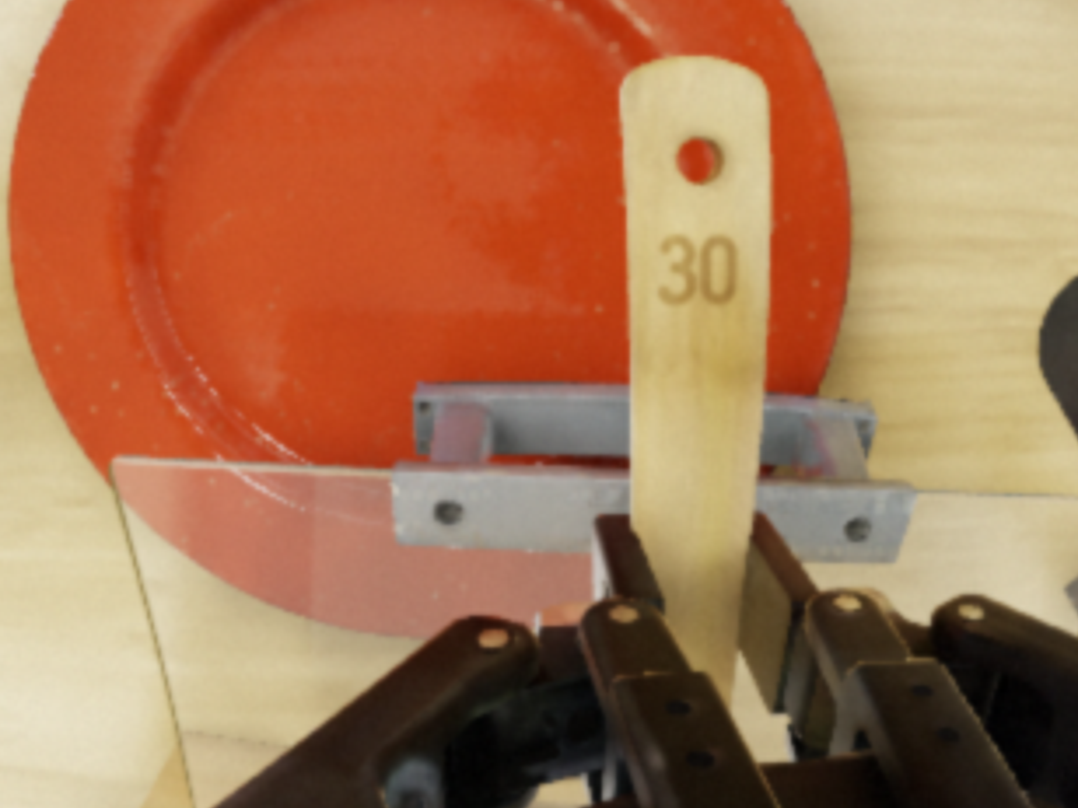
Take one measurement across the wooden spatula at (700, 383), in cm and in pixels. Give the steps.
Real size ~ 2.2 cm
Opposite edges: (630, 383), (762, 383)
Apparent size = 762 - 630 = 132 px
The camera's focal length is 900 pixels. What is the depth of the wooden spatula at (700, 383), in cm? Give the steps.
Depth = focal length * real size / apparent size = 900 * 2.2 / 132 = 15.0 cm
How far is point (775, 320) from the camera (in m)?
0.251
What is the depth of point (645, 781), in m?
0.084
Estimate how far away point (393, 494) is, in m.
0.218
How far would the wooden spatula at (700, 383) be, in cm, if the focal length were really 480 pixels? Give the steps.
Depth = focal length * real size / apparent size = 480 * 2.2 / 132 = 8.0 cm
